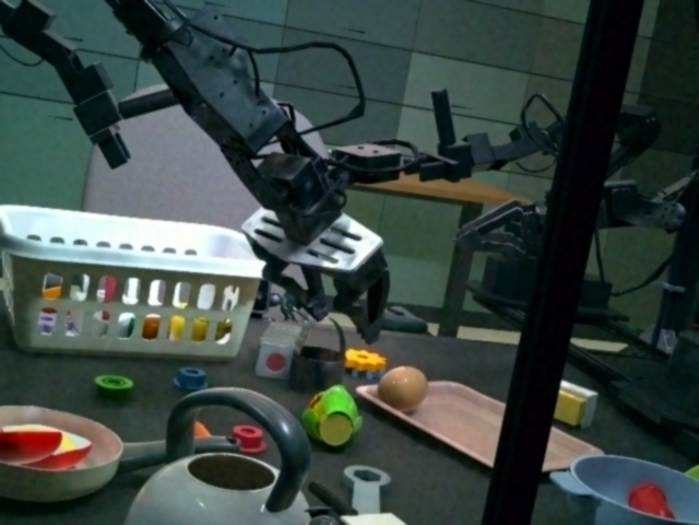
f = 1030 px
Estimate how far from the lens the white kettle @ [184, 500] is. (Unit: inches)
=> I'd say 23 inches.
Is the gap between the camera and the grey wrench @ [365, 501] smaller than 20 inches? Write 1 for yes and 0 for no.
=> 0
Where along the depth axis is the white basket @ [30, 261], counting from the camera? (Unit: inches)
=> Roughly 38 inches from the viewpoint.
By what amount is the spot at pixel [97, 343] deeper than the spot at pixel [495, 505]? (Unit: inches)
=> Close to 17 inches.
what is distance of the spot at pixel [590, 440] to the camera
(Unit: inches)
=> That's 41 inches.
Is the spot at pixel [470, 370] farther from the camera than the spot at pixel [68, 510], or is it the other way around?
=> The spot at pixel [470, 370] is further.
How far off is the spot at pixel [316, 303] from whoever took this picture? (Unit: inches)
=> Somewhere near 38 inches.
